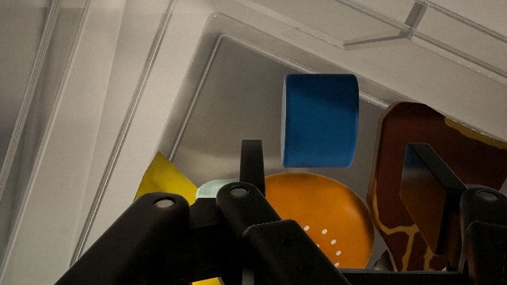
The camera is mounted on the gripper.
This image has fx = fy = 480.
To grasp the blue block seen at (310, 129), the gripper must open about 3 centimetres.
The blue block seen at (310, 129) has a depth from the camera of 19 centimetres.
